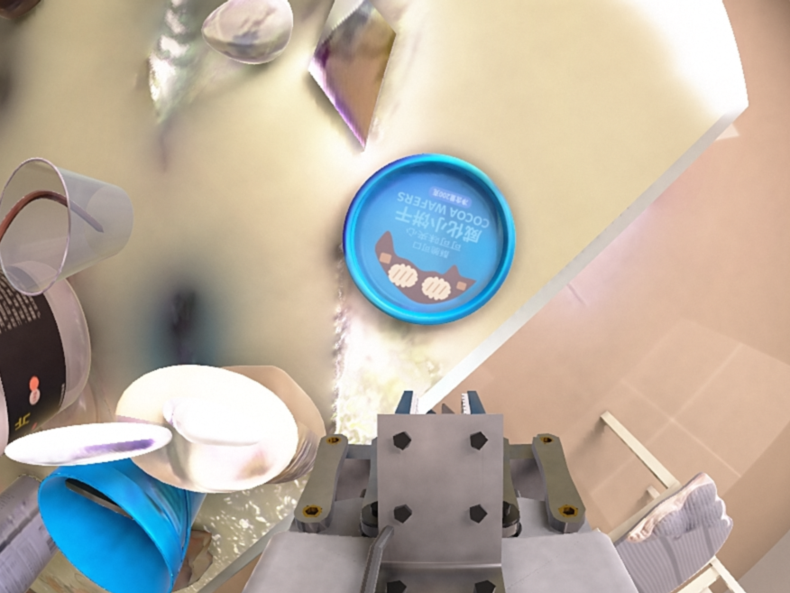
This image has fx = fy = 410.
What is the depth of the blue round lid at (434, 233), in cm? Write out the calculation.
True span ~ 11.4 cm
Opposite edges: (368, 300), (489, 178)
Span in the image = sqrt((489 - 368)**2 + (300 - 178)**2) = 172 px
Depth = focal length * true span / span in the image = 410 * 11.4 / 172 = 27.2 cm
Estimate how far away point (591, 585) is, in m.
0.078
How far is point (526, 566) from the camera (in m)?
0.086
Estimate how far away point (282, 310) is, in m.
0.281
